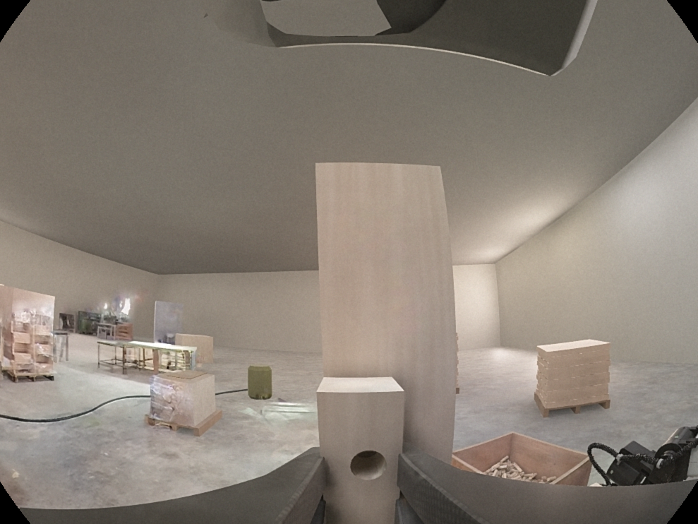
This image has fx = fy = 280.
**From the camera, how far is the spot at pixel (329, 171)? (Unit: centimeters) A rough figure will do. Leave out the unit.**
10

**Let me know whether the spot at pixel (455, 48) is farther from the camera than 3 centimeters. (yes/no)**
No

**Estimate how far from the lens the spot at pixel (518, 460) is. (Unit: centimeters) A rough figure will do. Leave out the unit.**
61

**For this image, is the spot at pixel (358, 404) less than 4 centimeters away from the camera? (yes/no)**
No

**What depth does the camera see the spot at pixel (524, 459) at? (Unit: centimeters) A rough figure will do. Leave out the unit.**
59

